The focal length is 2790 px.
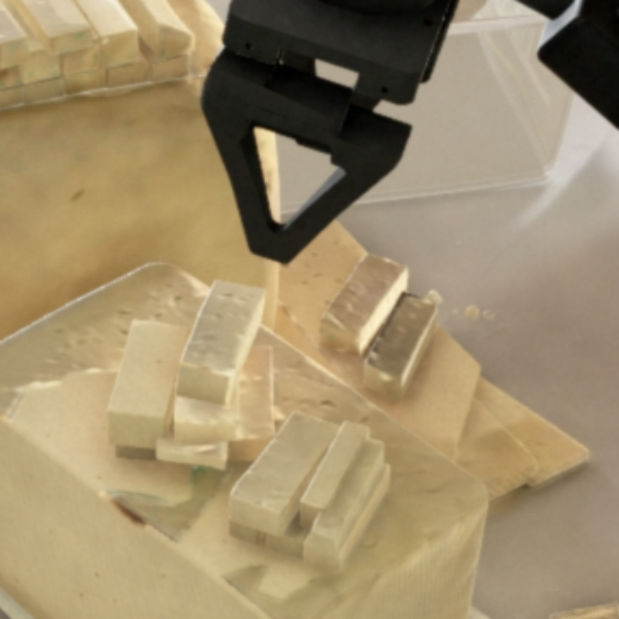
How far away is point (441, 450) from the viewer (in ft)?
3.50

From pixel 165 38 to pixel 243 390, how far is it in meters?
0.14

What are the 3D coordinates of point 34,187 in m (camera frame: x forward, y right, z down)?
(1.020, -0.101, -0.045)

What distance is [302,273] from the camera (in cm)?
114.5

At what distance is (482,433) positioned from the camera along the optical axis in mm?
1080

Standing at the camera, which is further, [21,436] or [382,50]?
[21,436]

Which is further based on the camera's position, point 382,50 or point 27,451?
point 27,451

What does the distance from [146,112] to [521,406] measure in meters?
0.20

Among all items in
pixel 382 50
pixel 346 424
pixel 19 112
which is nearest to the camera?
pixel 382 50

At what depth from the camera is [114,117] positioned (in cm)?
102.1

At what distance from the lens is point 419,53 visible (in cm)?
88.4

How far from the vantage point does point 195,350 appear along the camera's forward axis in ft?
3.07

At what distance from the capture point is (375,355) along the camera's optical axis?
1.09 m

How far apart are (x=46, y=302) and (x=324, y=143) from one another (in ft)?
0.65

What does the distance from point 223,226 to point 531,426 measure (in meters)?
0.15

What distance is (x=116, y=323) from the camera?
100.5 centimetres

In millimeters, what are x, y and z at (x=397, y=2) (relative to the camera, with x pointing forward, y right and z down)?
(893, 28, -98)

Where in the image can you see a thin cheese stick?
(333,529)
